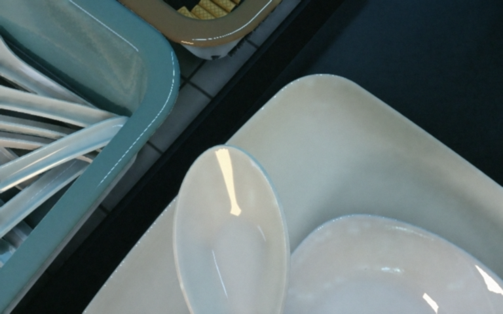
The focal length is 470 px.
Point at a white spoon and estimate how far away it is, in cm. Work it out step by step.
Location: (230, 239)
Opposite edges: (173, 229), (288, 229)
Apparent size = 288 − 173 = 115 px
Real size ≈ 3.9 cm
Depth = focal length × real size ÷ apparent size = 470 × 3.9 ÷ 115 = 15.9 cm
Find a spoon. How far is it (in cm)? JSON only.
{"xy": [50, 110], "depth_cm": 27.0}
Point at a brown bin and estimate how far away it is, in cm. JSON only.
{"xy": [216, 38], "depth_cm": 21.4}
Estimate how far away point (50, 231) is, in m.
0.189
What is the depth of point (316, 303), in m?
0.255
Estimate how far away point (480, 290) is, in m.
0.237
